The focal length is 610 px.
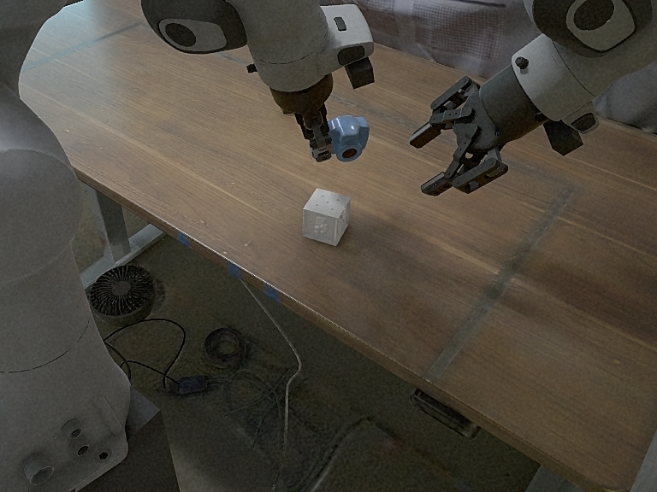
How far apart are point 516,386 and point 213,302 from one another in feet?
4.451

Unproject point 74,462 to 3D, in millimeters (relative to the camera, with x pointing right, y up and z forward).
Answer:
(-248, -212, 576)

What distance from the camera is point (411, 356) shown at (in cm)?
73.5

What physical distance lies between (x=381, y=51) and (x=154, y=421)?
1.003m

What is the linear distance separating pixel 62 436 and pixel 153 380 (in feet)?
3.945

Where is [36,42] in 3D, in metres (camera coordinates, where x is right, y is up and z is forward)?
(-0.655, 0.458, 1.319)

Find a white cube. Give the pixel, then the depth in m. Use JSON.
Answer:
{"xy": [324, 207], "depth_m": 0.854}

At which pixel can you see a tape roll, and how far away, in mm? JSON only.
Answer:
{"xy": [237, 358], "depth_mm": 1742}

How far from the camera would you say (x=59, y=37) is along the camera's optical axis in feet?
4.408

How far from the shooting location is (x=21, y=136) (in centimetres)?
34.1

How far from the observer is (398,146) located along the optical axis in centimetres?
107.6

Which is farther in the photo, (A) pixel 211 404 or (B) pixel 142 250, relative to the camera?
(B) pixel 142 250

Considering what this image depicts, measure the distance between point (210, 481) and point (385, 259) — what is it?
3.065 feet

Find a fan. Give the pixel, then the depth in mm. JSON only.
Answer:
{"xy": [106, 301], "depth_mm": 1805}

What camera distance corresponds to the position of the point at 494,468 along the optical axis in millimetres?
1580

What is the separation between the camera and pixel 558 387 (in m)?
0.717

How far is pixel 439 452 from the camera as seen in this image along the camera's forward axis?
1.602 meters

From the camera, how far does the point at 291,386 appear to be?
172.0cm

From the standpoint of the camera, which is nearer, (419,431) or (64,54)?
(64,54)

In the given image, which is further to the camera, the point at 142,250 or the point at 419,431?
the point at 142,250
